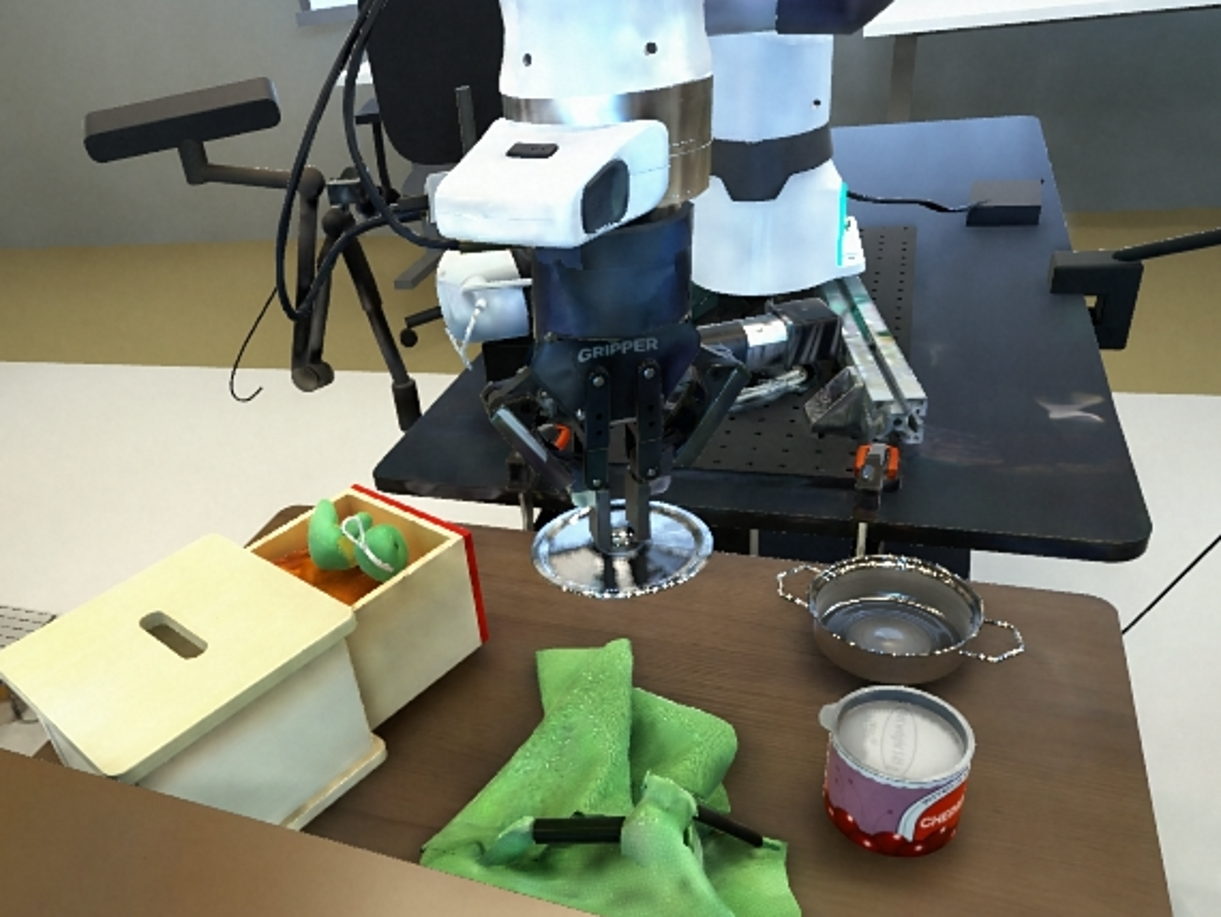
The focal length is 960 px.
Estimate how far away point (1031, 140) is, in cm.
142.7
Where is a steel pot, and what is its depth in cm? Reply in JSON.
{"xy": [909, 605], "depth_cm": 62.9}
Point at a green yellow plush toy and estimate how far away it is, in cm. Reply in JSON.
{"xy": [328, 549], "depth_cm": 59.1}
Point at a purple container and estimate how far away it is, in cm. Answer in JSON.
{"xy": [892, 804], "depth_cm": 45.7}
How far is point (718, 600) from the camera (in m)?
0.661
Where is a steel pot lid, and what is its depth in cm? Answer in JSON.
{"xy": [675, 543], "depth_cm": 52.2}
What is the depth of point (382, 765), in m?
0.576
